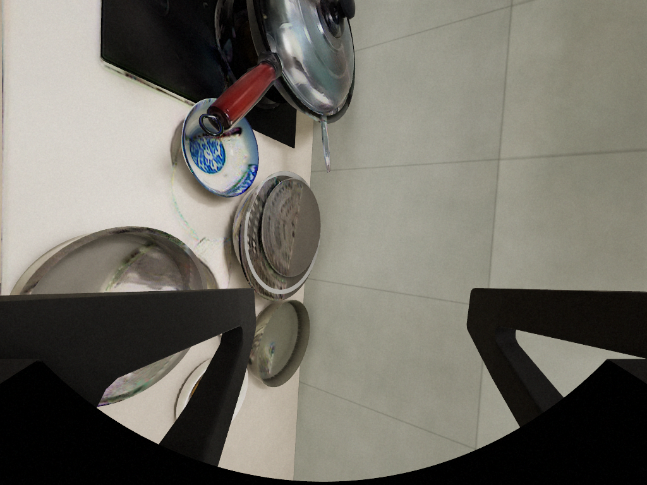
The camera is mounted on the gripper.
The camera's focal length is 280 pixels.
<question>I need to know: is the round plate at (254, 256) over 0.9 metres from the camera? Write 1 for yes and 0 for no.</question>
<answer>0</answer>
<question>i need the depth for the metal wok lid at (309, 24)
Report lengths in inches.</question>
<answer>17.8</answer>
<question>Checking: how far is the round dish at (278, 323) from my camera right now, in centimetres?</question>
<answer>71.5</answer>
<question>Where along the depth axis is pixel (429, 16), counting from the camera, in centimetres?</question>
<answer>63.7</answer>
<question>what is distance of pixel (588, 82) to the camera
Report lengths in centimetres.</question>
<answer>50.3</answer>
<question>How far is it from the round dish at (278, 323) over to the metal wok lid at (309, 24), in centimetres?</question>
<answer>61.7</answer>
